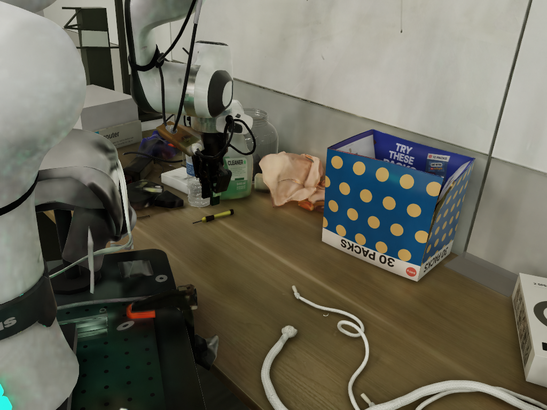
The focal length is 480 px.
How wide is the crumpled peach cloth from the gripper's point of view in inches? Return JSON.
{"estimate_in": 6.4}
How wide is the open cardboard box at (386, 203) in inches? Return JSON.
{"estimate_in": 11.5}
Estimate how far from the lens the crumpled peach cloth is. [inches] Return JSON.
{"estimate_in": 49.7}
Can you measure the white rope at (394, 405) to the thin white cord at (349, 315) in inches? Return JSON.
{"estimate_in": 8.2}
